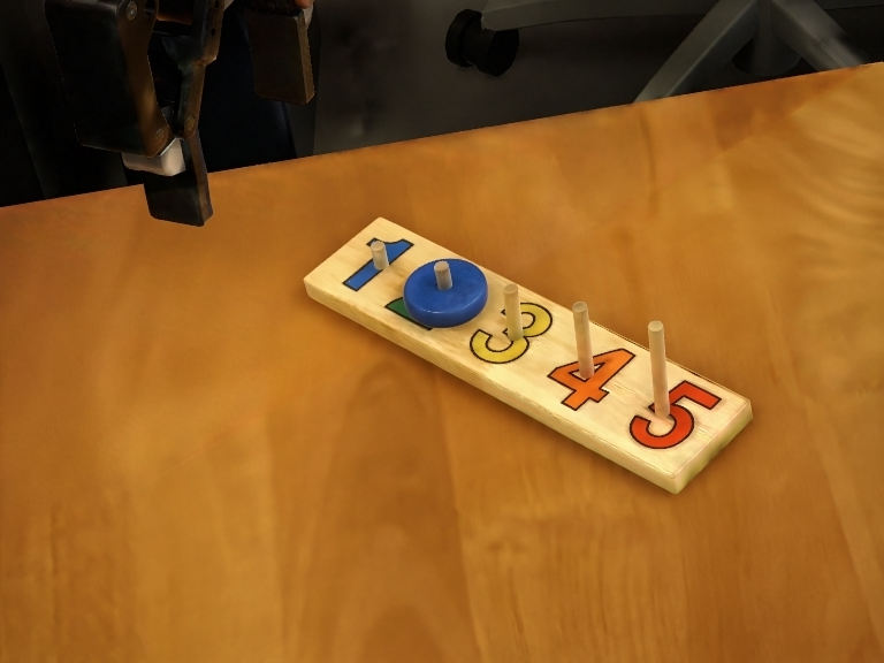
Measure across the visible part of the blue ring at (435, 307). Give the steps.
True span ≈ 3.8 cm
Edge pixels: (402, 292), (487, 292)
Span in pixels = 487 - 402 = 85 px
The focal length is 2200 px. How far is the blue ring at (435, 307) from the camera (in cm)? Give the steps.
Distance from the camera = focal length × true span / span in pixels = 2200 × 3.8 / 85 = 98.4 cm
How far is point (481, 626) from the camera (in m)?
0.874
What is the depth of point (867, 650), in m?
0.842
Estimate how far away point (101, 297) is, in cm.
104.8
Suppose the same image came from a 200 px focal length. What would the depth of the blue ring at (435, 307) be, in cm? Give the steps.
Distance from the camera = focal length × true span / span in pixels = 200 × 3.8 / 85 = 8.9 cm
